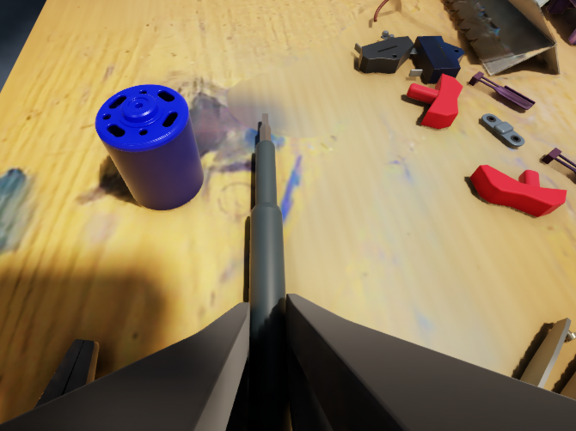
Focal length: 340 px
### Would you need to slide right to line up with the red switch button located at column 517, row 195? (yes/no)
yes

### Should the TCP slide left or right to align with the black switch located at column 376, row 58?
right

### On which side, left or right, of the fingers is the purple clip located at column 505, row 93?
right

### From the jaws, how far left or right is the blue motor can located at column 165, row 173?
left 3.1 cm

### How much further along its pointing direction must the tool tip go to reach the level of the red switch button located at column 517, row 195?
approximately 2.7 cm

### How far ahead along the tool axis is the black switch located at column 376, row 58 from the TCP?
approximately 8.0 cm

